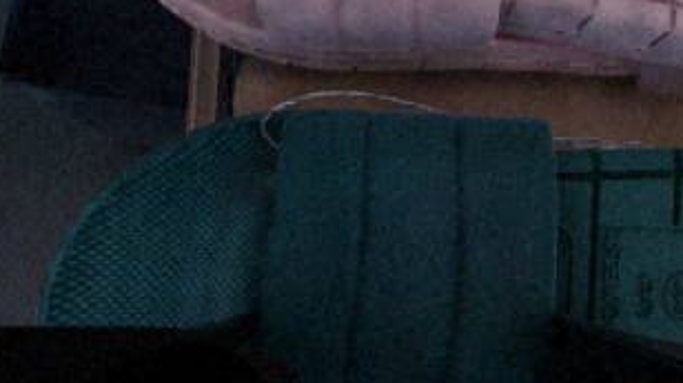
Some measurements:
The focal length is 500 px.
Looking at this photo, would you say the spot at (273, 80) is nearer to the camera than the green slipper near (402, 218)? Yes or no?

no

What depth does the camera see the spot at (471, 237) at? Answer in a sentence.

I'd say 12.2 centimeters.

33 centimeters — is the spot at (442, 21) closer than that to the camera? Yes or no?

yes

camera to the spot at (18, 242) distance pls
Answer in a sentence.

It's 112.5 centimeters away.

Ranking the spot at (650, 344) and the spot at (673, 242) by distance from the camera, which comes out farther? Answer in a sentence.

My answer is the spot at (673, 242).

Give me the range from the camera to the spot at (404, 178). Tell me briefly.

Depth: 12.8 centimeters.

